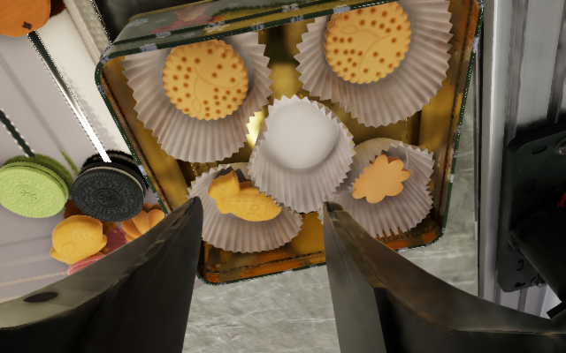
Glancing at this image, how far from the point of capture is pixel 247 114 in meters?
0.212

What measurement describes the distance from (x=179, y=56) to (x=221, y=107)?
0.121ft

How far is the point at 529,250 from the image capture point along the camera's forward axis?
29.4cm

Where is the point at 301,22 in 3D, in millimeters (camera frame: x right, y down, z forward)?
(10, -86, 202)

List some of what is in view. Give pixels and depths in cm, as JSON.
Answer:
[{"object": "green round cookie", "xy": [42, 187], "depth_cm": 24.2}, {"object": "black round cookie", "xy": [105, 188], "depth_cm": 24.4}, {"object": "golden round cookie", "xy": [207, 71], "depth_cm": 20.1}, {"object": "fish-shaped cookie", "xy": [69, 238], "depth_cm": 25.8}]

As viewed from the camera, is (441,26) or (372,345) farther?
(441,26)

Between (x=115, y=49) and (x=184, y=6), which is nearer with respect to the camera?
(x=115, y=49)

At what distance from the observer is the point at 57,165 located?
24.4 cm

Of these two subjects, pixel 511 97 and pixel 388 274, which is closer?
pixel 388 274

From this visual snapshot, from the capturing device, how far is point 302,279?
0.355 metres

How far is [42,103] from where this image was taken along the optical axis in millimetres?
215

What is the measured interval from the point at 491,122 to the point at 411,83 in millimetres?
86

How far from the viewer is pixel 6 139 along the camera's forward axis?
22.8 cm

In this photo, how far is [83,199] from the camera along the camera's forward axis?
0.248 meters

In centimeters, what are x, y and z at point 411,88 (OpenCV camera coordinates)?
(7.6, -5.2, 21.5)

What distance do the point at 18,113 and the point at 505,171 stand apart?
1.109 feet

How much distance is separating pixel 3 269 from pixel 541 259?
1.418 feet

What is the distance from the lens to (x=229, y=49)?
0.196 meters
